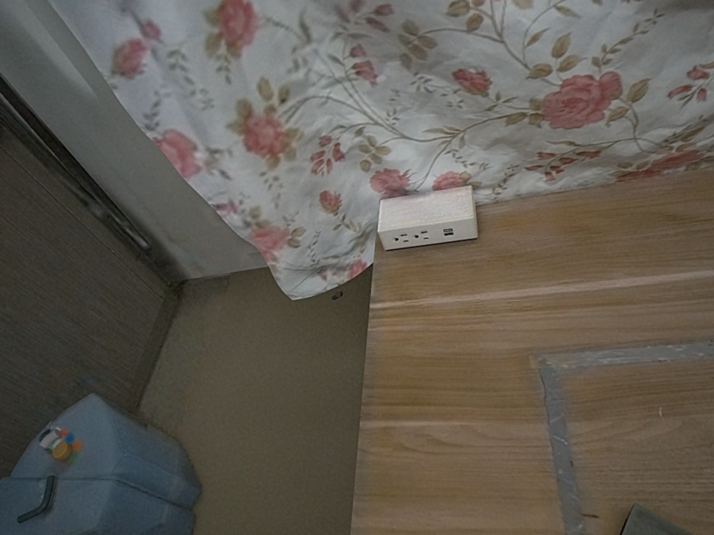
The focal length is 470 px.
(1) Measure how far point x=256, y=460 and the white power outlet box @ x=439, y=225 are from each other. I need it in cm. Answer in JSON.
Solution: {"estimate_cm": 117.7}
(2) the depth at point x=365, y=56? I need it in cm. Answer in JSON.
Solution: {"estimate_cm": 54.6}
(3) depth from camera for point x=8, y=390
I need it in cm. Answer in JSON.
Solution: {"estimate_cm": 142.1}
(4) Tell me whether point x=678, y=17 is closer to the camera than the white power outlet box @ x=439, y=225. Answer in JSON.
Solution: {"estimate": true}
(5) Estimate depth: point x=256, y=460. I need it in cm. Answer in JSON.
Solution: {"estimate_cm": 151.8}
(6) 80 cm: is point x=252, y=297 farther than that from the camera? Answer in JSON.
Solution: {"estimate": true}
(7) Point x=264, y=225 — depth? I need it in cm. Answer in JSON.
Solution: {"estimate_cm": 66.7}
